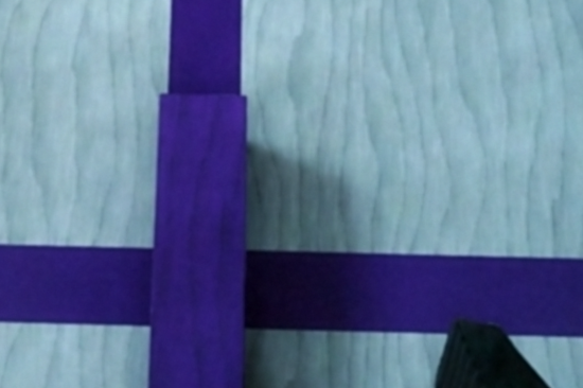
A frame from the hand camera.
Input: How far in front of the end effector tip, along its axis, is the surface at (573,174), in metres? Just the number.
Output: 0.056
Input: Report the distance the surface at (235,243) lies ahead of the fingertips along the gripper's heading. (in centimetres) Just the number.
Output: 2.8
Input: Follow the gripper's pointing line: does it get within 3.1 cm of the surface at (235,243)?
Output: Yes
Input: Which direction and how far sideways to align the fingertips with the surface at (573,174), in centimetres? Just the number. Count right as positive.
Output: +7.3
